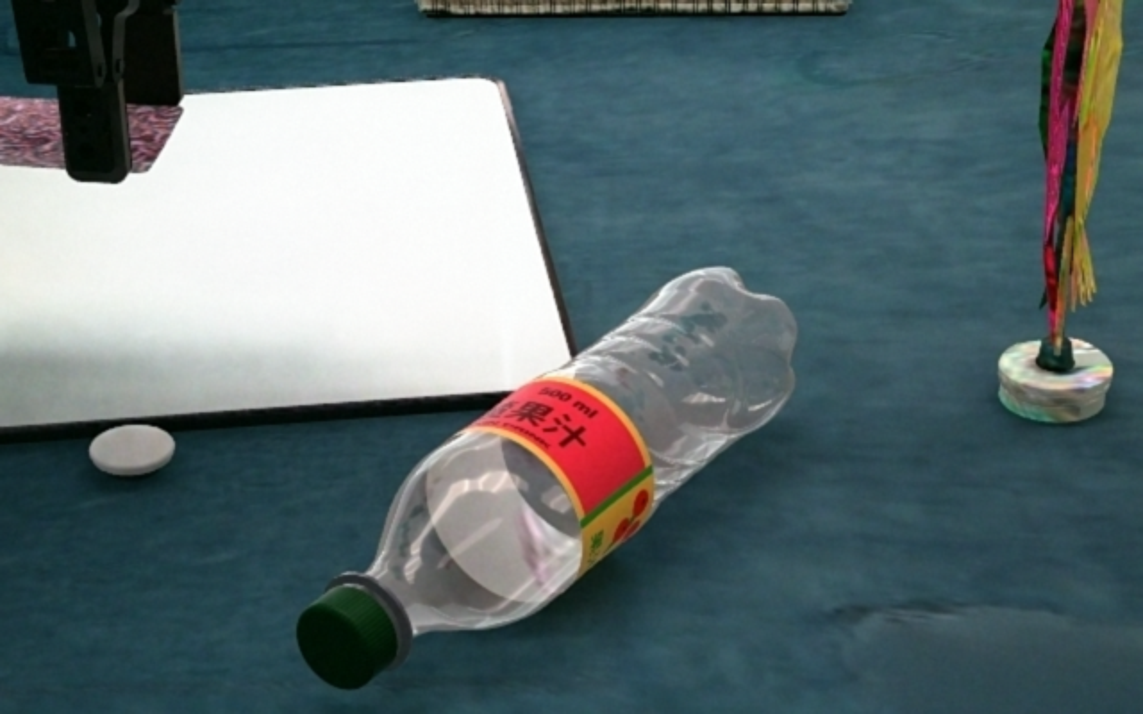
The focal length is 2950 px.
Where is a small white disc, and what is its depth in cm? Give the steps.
Location: (141, 459)
Endpoints: (89, 453), (173, 453)
Size in pixels = 173 − 89 = 84 px
Physical size ≈ 3.0 cm
Depth = focal length × physical size / size in pixels = 2950 × 3.0 / 84 = 105.4 cm
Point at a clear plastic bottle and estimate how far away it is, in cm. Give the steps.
Location: (456, 509)
Endpoints: (512, 394), (626, 540)
Size in pixels = √((626 − 512)² + (540 − 394)²) = 185 px
Physical size ≈ 6.1 cm
Depth = focal length × physical size / size in pixels = 2950 × 6.1 / 185 = 97.3 cm
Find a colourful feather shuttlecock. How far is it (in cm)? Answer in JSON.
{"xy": [1079, 124], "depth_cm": 102.9}
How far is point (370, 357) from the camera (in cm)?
111.2
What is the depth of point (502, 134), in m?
1.29
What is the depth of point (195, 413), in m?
1.07
